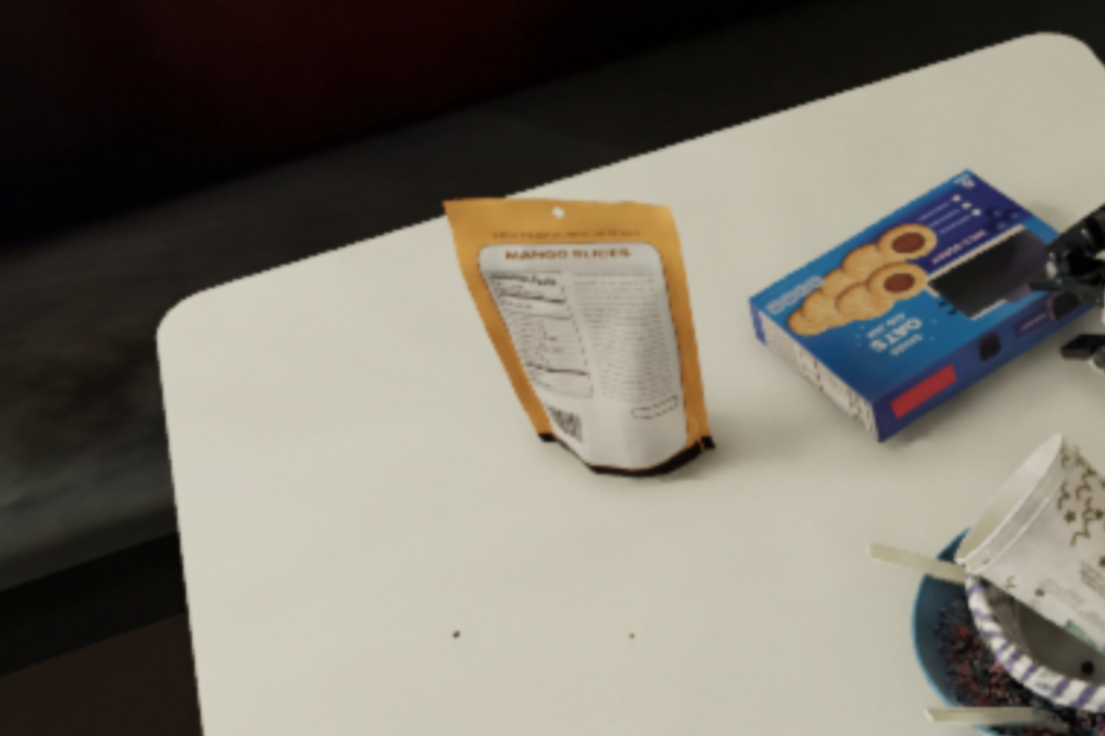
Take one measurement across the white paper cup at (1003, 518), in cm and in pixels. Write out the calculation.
Physical size ≈ 8.2 cm
Edges: (966, 563), (1067, 442)
Size in the image = √((1067 − 966)² + (563 − 442)²) = 158 px
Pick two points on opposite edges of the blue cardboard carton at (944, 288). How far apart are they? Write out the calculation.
Physical size ≈ 20.2 cm
Edges: (804, 378), (1046, 224)
Size in the image = √((1046 − 804)² + (378 − 224)²) = 287 px
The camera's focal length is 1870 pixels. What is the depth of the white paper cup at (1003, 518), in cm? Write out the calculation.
Depth = focal length × physical size ÷ size in the image = 1870 × 8.2 ÷ 158 = 97.1 cm
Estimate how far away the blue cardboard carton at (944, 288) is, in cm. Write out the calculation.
Depth = focal length × physical size ÷ size in the image = 1870 × 20.2 ÷ 287 = 131.6 cm
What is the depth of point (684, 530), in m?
1.198
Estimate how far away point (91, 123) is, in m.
1.891
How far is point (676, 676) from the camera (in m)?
1.116
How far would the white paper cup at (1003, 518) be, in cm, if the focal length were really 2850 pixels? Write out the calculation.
Depth = focal length × physical size ÷ size in the image = 2850 × 8.2 ÷ 158 = 147.9 cm
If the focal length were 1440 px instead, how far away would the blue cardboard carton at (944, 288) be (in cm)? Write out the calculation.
Depth = focal length × physical size ÷ size in the image = 1440 × 20.2 ÷ 287 = 101.4 cm
